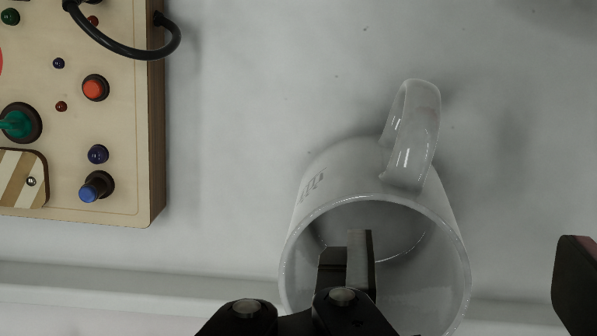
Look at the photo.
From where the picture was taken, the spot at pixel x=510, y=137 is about 0.324 metres away.
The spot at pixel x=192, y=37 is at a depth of 0.326 metres.
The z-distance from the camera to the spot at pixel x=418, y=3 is 0.309 metres.
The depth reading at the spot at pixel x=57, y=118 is 0.316 metres.
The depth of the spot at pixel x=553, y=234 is 0.338 metres.
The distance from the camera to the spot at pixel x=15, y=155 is 0.319 metres.
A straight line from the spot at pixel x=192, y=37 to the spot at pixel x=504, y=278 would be 0.223 metres long.
